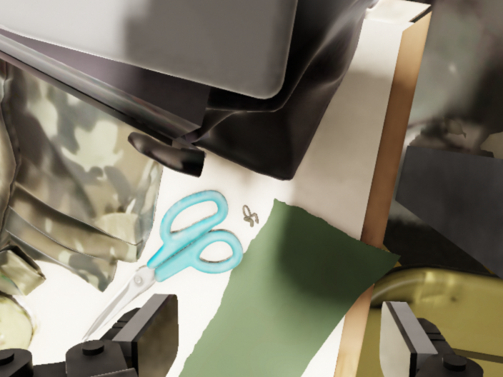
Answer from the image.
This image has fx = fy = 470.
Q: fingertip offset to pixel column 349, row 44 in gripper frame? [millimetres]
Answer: right 47 mm, then up 132 mm, then forward 275 mm
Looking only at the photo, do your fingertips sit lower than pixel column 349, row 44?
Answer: yes
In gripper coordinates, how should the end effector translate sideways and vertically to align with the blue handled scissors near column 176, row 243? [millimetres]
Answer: left 112 mm, then down 47 mm
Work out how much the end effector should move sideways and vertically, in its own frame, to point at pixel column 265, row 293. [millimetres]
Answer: left 26 mm, then down 98 mm
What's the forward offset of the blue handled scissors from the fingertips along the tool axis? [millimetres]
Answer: 287 mm
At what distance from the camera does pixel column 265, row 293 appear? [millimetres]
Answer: 461 mm
